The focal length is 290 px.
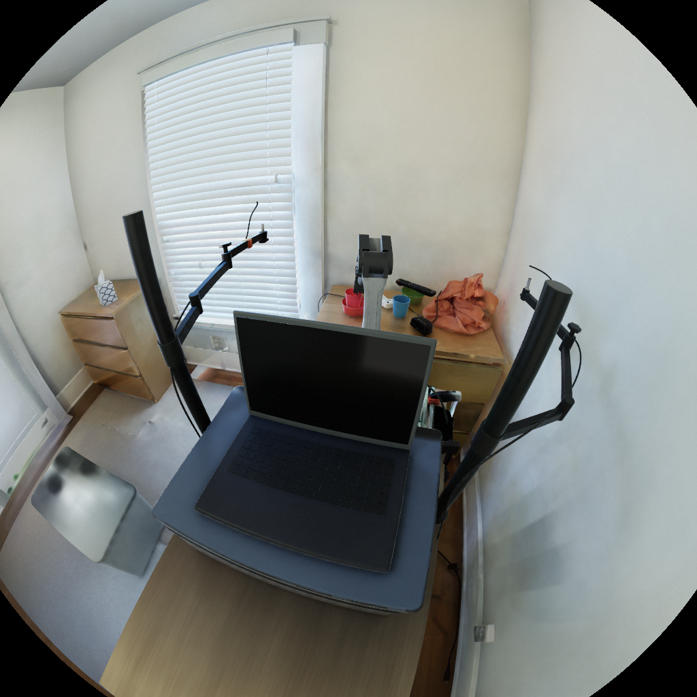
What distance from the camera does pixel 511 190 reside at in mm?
1083

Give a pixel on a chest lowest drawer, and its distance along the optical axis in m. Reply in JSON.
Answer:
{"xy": [137, 388], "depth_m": 1.662}

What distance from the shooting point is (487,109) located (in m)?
0.876

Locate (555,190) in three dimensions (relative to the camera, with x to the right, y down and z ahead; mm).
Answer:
(733, -562, 747)

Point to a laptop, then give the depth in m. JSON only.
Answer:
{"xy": [355, 453], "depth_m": 0.531}

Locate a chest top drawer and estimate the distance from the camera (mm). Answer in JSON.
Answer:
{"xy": [102, 329], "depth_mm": 1372}

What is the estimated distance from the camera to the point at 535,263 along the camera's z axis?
94.5cm

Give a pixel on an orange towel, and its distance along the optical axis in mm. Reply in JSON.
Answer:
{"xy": [457, 303], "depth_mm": 1248}

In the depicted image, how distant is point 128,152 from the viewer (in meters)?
1.145

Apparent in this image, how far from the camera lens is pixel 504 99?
82.2 cm

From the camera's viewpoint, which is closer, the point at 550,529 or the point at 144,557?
the point at 550,529

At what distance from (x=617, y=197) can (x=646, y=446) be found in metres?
0.583

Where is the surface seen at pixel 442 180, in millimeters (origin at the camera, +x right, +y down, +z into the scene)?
(426, -766, 1130)

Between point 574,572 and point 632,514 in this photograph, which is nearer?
point 632,514

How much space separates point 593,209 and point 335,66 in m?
1.175

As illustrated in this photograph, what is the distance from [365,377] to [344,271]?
110.7cm

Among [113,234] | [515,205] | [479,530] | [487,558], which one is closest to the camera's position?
[487,558]

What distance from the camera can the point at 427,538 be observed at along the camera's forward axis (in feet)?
1.345

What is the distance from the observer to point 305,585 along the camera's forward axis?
1.125ft

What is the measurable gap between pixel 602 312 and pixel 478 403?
2.545 ft

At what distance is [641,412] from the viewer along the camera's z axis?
1.210ft
